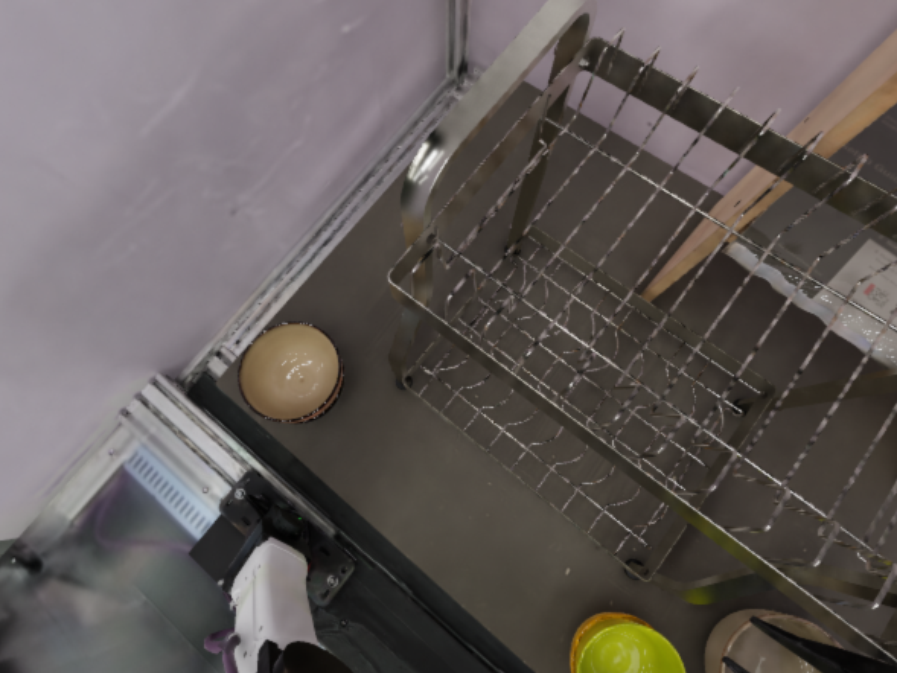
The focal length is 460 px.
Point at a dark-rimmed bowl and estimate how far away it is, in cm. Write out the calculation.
Location: (282, 358)
Edge pixels: (237, 372), (342, 372)
Apparent size = 342 - 237 = 105 px
Physical size ≈ 13.5 cm
Distance = focal length * physical size / apparent size = 460 * 13.5 / 105 = 59.1 cm
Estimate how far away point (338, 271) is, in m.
0.721
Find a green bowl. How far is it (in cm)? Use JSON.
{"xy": [620, 658], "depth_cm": 53.0}
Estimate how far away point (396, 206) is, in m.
0.742
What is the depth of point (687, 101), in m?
0.338
